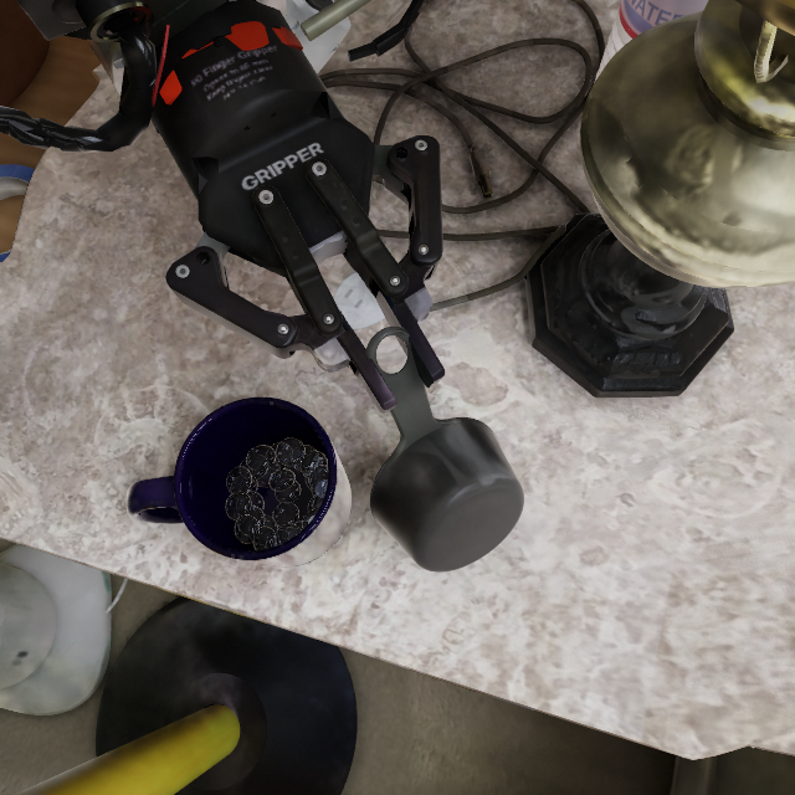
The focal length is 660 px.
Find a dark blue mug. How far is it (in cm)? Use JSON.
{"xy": [206, 486], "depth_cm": 37.3}
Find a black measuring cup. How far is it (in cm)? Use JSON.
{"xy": [442, 493], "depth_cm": 32.3}
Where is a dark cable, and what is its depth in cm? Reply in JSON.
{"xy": [481, 174], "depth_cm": 47.7}
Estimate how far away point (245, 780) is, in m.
0.819
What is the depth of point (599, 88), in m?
0.291
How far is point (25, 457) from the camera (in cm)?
44.1
